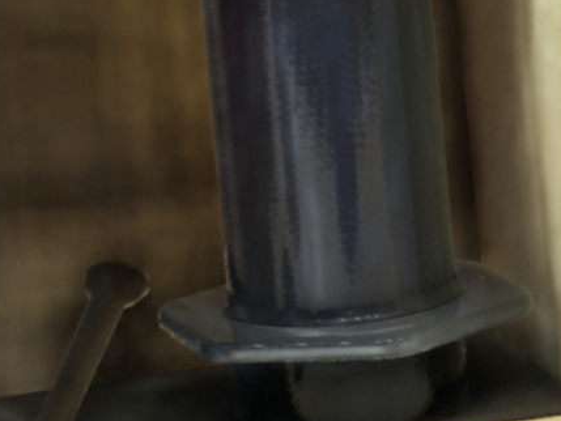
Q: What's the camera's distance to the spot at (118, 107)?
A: 1.46m.
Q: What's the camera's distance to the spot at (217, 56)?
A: 1.38m.
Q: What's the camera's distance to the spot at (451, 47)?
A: 1.48m.
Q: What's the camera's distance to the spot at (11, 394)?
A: 1.46m.
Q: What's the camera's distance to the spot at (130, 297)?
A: 1.43m.
